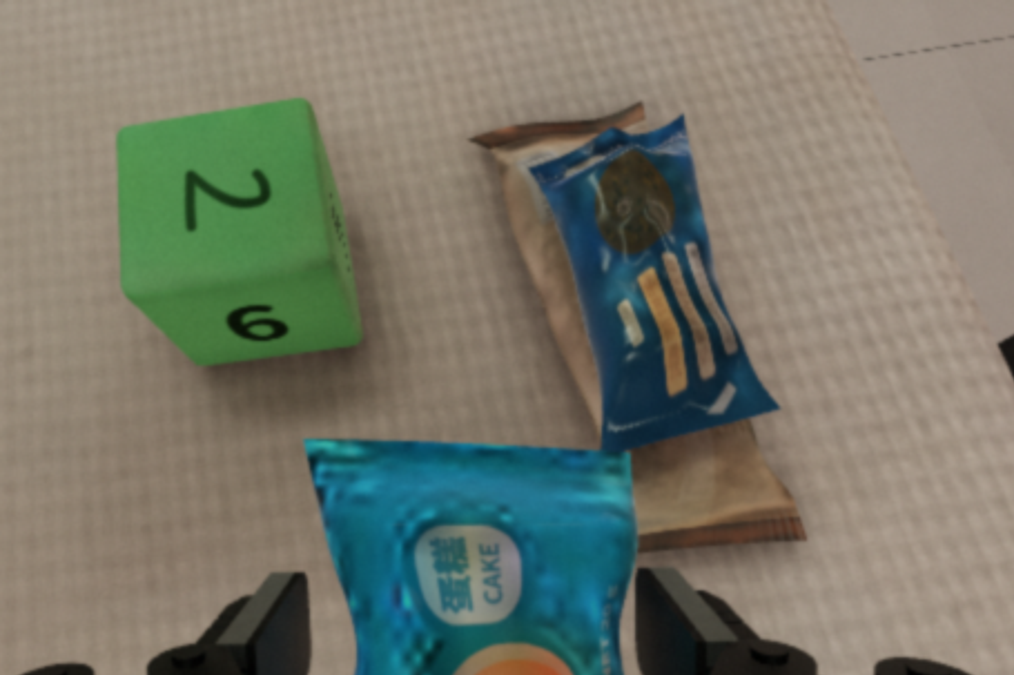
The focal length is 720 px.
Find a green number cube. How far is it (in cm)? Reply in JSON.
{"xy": [266, 259], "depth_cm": 23.8}
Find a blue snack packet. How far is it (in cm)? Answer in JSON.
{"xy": [645, 326], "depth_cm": 23.0}
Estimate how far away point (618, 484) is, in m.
0.15
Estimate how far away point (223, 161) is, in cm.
25.2
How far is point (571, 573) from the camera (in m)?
0.13
